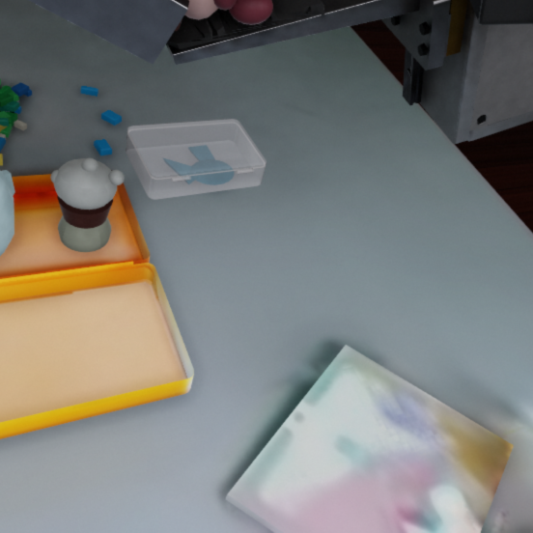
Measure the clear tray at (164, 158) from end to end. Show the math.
Physical size ≈ 10.1 cm
Endpoints: (131, 164), (259, 149)
Apparent size = √((259 − 131)² + (164 − 149)²) = 129 px
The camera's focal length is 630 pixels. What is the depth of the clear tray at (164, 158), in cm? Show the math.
Distance from the camera = focal length × physical size ÷ apparent size = 630 × 10.1 ÷ 129 = 49.3 cm
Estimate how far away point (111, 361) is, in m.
0.373
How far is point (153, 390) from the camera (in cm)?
35.2
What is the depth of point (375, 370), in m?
0.418
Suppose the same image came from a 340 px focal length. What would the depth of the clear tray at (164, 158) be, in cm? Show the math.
Distance from the camera = focal length × physical size ÷ apparent size = 340 × 10.1 ÷ 129 = 26.6 cm
